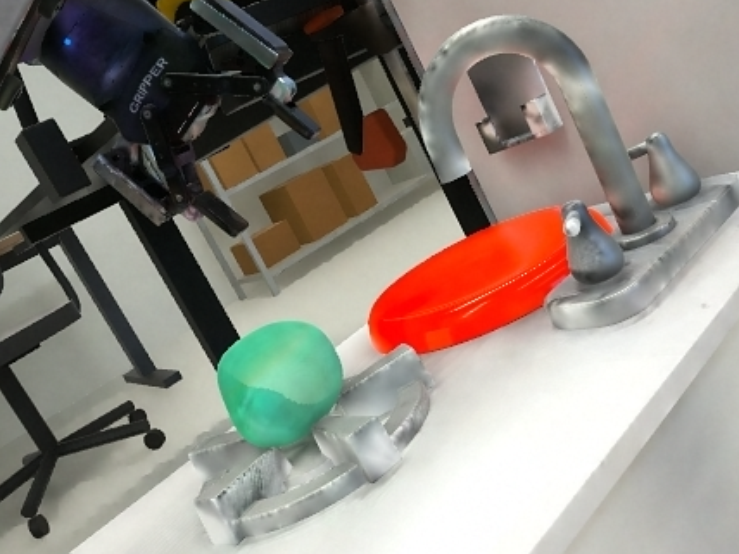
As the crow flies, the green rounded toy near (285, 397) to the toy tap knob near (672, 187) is twenty-five centimetres.
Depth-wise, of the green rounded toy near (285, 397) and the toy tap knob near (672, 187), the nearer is the green rounded toy.
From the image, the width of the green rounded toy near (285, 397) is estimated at six centimetres.
